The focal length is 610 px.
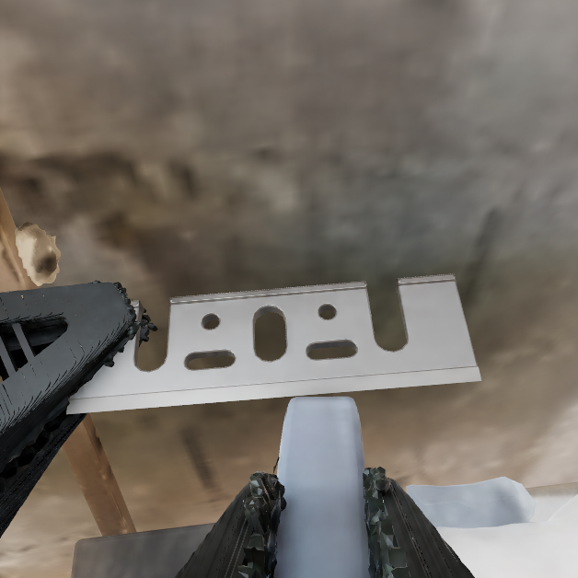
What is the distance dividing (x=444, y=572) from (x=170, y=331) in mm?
98

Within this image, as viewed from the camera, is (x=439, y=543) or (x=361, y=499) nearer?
(x=439, y=543)

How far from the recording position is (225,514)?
0.08 meters

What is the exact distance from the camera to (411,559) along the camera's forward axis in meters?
0.07

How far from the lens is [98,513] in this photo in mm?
355

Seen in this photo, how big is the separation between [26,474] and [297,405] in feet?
0.21

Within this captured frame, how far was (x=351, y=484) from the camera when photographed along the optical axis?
0.10 meters

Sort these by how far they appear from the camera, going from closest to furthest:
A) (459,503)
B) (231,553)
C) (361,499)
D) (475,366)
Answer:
(231,553) < (361,499) < (475,366) < (459,503)

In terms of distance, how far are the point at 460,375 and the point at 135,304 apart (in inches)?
3.14

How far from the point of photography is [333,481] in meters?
0.10

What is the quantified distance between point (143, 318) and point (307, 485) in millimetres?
74

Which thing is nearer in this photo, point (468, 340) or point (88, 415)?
point (468, 340)

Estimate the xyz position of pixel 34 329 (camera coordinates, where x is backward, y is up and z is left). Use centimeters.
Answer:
(-14.8, -1.0, 6.1)

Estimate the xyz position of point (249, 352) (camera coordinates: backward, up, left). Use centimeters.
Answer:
(-14.3, -1.5, 0.9)

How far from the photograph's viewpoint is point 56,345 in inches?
5.52

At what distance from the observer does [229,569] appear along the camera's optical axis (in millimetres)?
64

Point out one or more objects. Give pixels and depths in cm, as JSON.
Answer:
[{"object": "slotted metal plate", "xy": [434, 301], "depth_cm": 14.8}]

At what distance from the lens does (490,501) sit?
0.625 feet
